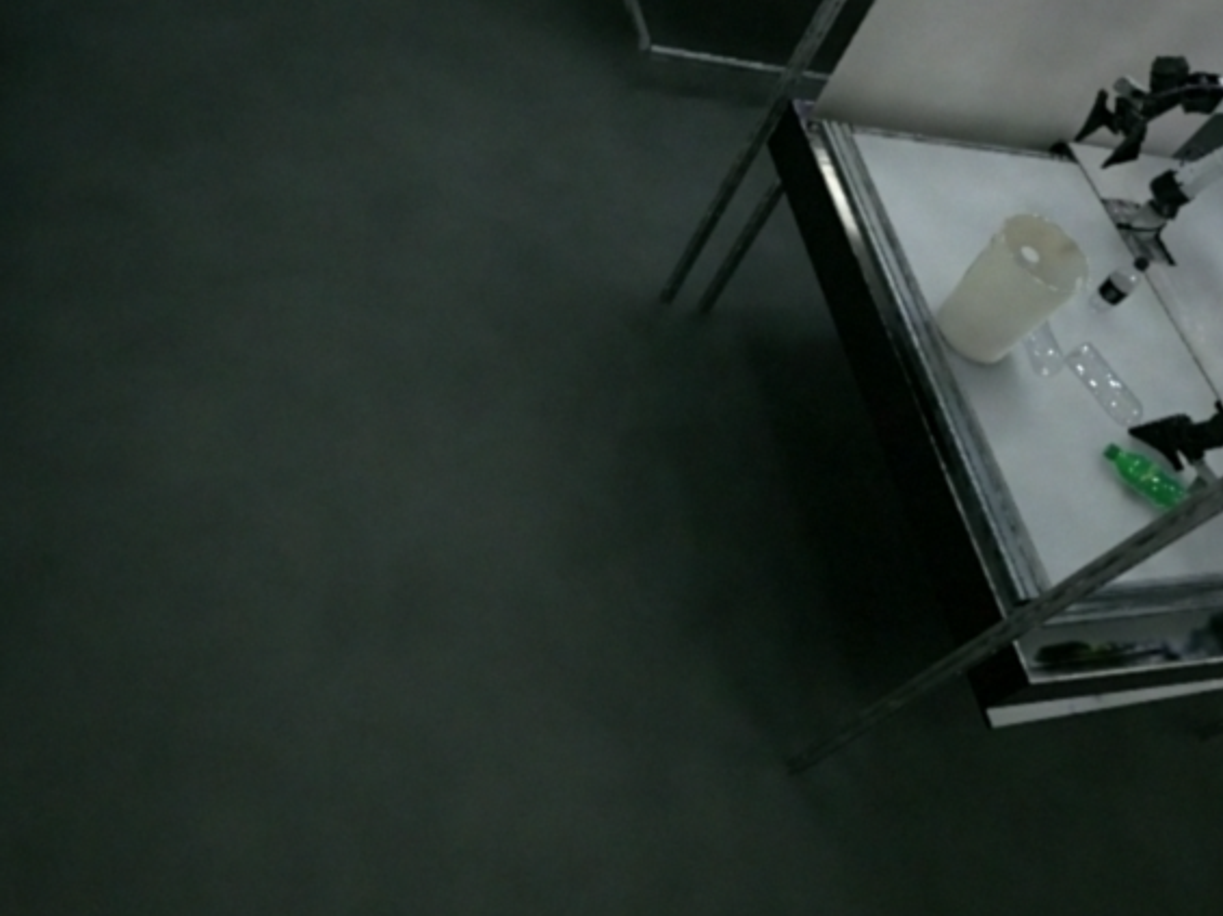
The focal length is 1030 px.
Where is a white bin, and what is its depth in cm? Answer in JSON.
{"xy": [985, 297], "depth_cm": 191.5}
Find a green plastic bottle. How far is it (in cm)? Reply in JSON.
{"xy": [1146, 468], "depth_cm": 193.7}
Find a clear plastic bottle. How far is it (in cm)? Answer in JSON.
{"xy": [1111, 395], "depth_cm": 204.0}
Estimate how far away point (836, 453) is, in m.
2.777
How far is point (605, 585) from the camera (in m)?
2.290
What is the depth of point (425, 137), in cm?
289.1
